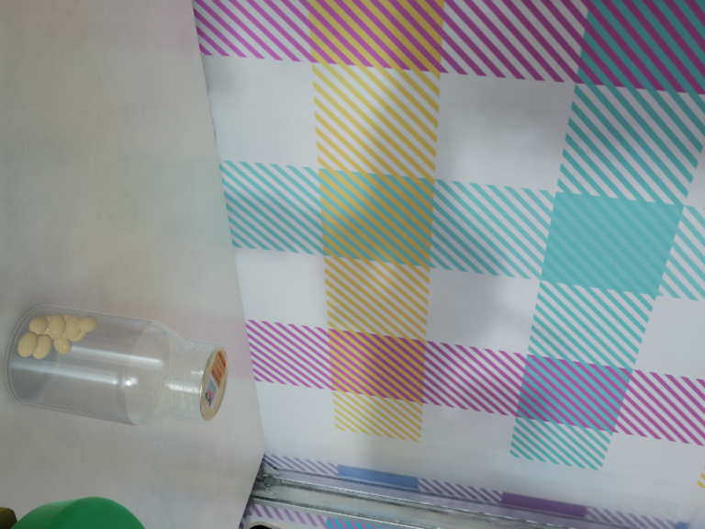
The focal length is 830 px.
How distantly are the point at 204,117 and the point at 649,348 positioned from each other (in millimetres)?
397

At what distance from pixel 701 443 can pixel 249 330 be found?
1.370 ft

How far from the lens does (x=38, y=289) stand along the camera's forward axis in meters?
0.405

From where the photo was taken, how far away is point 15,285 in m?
0.385

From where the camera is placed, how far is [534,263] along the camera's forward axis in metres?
0.641

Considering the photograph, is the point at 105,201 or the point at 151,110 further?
the point at 151,110

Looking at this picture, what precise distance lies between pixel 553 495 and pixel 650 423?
0.498 feet

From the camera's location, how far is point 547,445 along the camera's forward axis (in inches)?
31.07

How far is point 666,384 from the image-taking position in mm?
700

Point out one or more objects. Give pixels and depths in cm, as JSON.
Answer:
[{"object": "clear bottle", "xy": [82, 343], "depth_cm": 38.0}]

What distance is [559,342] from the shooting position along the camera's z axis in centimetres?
69.3

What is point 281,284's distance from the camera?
2.338 feet

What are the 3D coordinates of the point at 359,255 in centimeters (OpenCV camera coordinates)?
(0.6, -0.7, 67.3)

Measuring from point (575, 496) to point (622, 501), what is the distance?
4.6cm

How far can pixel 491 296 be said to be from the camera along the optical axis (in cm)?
67.4

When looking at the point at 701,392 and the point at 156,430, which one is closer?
the point at 156,430

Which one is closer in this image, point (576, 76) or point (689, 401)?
point (576, 76)

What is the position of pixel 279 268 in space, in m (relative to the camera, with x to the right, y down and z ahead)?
(-0.061, 0.003, 0.700)
